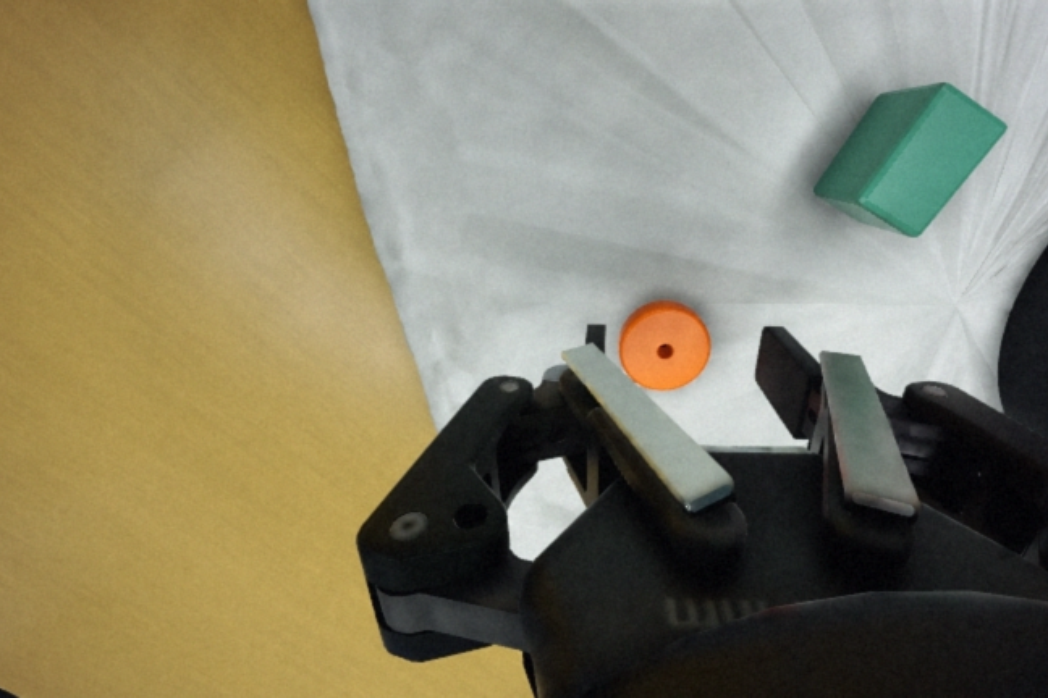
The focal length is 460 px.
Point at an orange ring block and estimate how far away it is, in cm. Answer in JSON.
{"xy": [665, 362], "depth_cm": 18.1}
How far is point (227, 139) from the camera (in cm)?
16.5
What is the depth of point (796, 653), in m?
0.036
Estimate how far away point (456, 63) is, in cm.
15.2
